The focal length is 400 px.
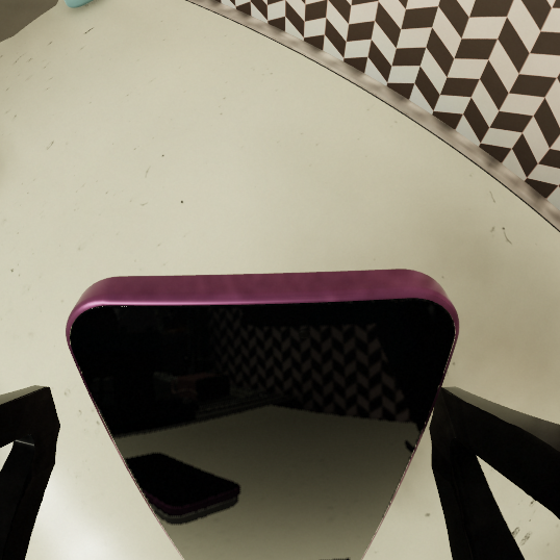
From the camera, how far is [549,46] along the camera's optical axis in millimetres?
193

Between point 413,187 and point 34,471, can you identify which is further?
point 413,187

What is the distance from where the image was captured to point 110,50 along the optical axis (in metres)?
0.333

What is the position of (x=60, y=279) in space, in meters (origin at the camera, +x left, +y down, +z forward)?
(0.150, 0.002, 0.249)

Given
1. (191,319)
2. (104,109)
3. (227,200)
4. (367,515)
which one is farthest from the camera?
(104,109)

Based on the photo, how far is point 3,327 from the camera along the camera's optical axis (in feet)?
0.778

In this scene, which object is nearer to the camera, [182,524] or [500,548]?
[500,548]

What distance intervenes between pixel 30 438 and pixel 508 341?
25.4 cm

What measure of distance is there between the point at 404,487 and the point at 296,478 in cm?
14.9

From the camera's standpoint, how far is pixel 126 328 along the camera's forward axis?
63 mm

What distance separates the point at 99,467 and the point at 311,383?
0.659 feet

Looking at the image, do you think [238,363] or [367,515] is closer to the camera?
[238,363]

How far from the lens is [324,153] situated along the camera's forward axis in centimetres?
27.9

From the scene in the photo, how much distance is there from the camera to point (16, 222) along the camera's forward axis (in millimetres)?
266

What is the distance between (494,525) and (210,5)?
501 millimetres

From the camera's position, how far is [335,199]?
0.266 metres

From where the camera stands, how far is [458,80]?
0.271 metres

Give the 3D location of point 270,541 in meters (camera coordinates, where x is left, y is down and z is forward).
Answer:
(0.003, 0.087, 0.115)

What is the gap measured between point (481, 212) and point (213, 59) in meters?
0.260

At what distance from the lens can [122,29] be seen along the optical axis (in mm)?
346

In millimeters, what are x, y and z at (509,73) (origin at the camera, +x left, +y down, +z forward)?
(-169, -146, 232)

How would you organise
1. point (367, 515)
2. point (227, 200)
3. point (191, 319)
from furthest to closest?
point (227, 200) → point (367, 515) → point (191, 319)
